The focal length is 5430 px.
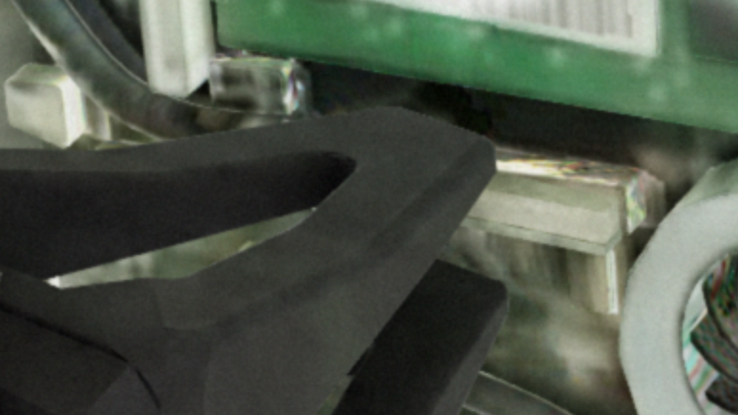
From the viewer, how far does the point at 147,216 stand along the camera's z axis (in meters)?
0.526

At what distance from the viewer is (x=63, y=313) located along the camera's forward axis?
0.475 meters

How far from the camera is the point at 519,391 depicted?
0.579 metres

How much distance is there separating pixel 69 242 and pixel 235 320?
0.049 metres

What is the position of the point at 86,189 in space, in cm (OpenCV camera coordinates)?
(-2.7, -0.2, 52.2)

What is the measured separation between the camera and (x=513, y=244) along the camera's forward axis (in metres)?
0.574

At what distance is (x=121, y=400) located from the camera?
0.466m

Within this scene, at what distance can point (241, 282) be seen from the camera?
1.609 feet

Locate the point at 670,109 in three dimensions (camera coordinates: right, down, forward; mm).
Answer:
(30, -10, 547)

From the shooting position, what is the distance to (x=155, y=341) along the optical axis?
0.470 m

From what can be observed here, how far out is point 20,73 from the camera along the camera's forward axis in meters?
0.593

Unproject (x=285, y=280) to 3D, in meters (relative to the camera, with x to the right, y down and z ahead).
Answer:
(-0.008, 0.007, 0.494)

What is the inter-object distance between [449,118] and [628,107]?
0.028m

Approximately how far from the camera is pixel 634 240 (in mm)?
566
